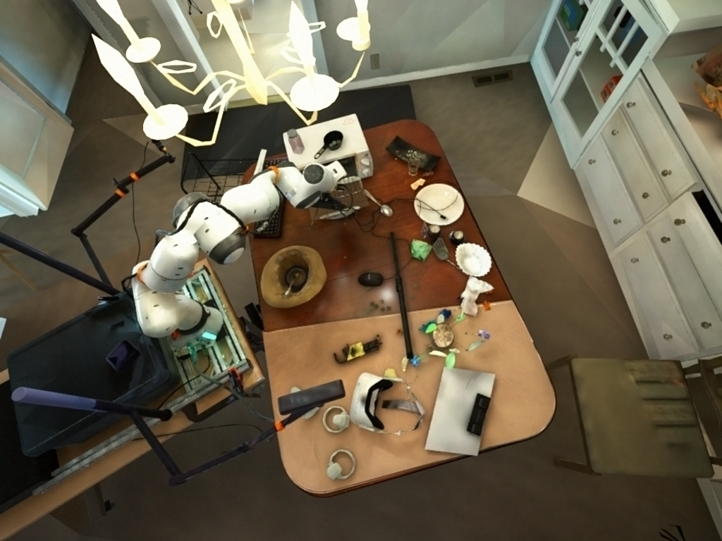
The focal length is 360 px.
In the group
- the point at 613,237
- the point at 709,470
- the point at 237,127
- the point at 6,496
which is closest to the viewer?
the point at 6,496

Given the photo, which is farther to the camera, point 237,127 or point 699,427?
point 237,127

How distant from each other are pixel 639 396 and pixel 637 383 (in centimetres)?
5.4

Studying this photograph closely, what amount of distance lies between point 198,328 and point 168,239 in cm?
48.1

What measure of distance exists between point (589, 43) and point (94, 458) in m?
3.206

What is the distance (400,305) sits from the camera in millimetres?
1477

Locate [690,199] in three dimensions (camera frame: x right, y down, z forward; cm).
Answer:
(144.5, -31.4, 159.8)

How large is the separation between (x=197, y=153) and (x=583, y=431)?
3.172 meters

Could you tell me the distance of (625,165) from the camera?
2.054 meters

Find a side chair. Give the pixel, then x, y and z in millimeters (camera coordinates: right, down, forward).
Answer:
[610, 403], at (1101, 585, 1606)

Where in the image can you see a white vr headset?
(364, 396)

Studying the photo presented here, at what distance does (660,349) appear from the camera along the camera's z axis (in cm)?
195.9

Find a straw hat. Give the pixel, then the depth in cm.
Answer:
(316, 267), 150.5 cm

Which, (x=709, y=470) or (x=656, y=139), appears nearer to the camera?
(x=709, y=470)

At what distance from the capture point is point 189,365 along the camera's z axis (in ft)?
4.594

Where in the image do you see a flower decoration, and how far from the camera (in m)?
(444,341), 1.388 m

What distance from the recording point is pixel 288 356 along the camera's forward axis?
4.850 feet

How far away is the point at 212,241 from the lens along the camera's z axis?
3.161 ft

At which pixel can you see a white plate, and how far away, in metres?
(433,196), 1.700 metres

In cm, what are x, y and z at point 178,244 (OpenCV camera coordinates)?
(-47.4, -6.8, 94.4)

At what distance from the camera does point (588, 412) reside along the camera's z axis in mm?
1601

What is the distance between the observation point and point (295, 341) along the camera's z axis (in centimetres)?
149.8
